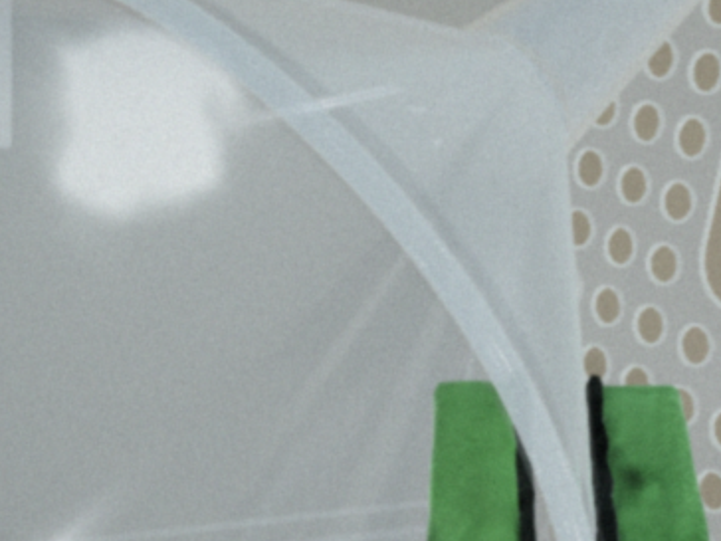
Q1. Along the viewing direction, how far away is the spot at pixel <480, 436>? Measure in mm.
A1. 133

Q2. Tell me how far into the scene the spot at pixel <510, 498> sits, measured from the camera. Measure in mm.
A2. 125

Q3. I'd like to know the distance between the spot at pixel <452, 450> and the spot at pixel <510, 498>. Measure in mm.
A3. 8

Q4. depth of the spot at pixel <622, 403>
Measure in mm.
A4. 138

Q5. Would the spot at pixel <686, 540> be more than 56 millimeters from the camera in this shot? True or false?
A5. true

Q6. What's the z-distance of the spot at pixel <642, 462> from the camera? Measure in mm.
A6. 129

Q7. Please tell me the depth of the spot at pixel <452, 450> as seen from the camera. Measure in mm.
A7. 131

